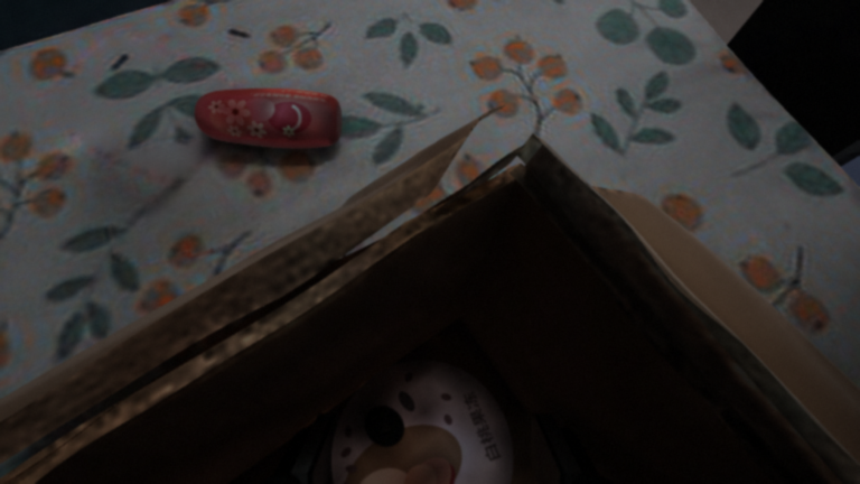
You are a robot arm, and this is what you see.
Question: Is the gripper more to the left than pixel (719,56) is? True or false?
Answer: True

Question: What move in the plane perpendicular to the gripper's axis makes the tool tip face pixel (205,199) head-on?
Answer: Left 13.4 centimetres, up 8.3 centimetres

Question: Looking down from my wrist, is pixel (171,24) off to my left? True or false?
Answer: True

Question: What is the distance between the camera and pixel (205,199)?
Answer: 26.6 centimetres

Question: Would moving the gripper 30 centimetres in its pointing direction leave it still before pixel (171,24)? True or false?
Answer: False

